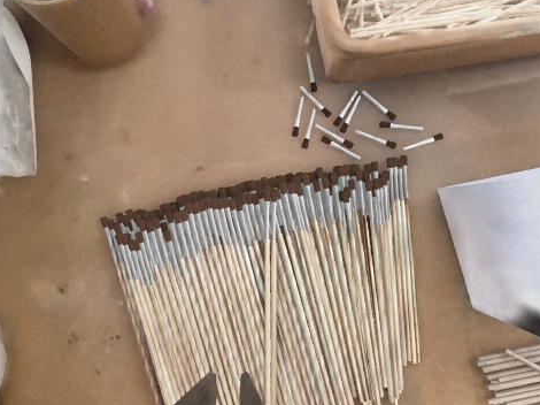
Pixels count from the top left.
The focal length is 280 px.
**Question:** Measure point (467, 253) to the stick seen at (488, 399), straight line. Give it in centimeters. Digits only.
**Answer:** 12.2

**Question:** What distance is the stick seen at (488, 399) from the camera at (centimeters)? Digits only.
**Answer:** 24.7

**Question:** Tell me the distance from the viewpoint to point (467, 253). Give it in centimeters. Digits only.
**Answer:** 25.6

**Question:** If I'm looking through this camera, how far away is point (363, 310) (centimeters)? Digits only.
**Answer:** 23.6

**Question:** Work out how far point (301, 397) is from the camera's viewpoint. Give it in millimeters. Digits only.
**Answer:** 219

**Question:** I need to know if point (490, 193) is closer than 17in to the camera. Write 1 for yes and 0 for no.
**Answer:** 1

